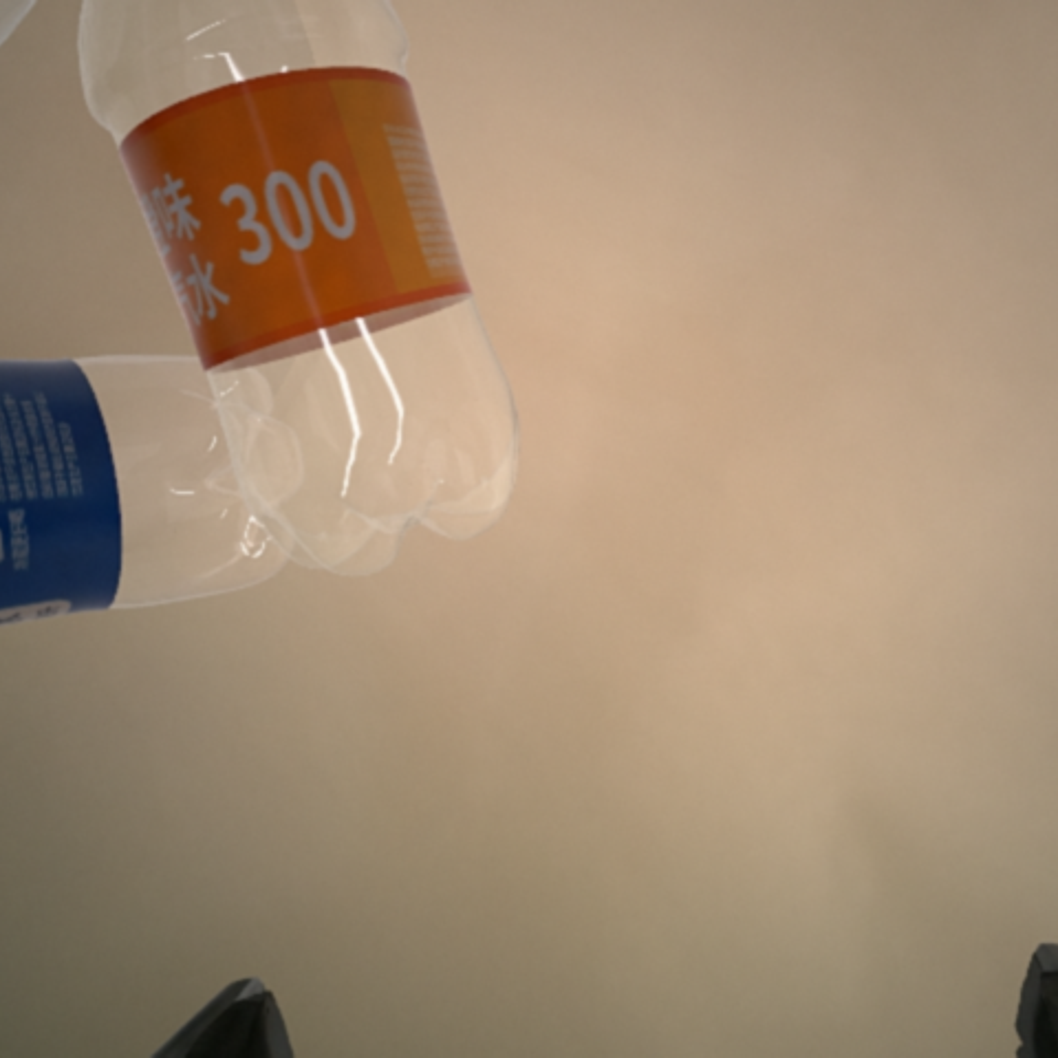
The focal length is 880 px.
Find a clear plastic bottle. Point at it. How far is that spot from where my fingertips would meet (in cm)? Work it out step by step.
Where the fingertips would meet: at (643, 1016), depth ~ 9.2 cm
Clear plastic bottle: at (314, 234), depth ~ 15.5 cm
Forward = object depth - fingertip depth = 15.5 - 9.2 = 6.3 cm
Right of the fingertips ~ -5.5 cm
Down from the fingertips ~ -10.3 cm
Total distance = sqrt(forward**2 + right**2 + down**2) = sqrt(6.3**2 + (-5.5)**2 + (-10.3)**2) = 13.3 cm
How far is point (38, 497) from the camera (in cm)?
17.3
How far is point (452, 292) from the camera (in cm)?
17.4
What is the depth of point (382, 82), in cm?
16.3
